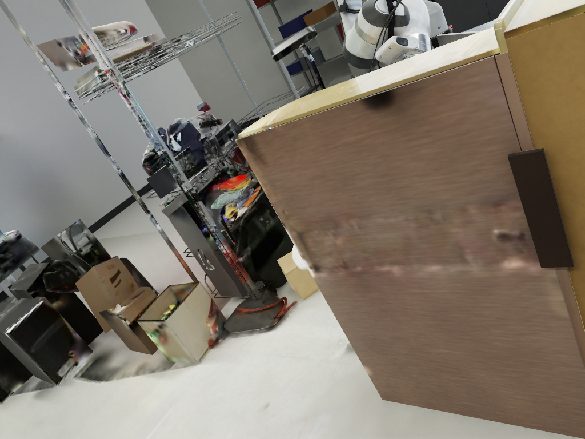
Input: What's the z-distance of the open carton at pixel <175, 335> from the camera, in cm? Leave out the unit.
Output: 209.0
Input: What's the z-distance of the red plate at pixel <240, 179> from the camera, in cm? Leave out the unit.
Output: 221.5
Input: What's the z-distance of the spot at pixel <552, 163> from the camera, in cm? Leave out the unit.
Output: 76.3
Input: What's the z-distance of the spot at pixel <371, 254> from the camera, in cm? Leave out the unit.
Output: 110.7
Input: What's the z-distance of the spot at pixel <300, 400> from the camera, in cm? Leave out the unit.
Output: 165.0
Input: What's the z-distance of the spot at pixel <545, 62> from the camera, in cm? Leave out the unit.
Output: 68.1
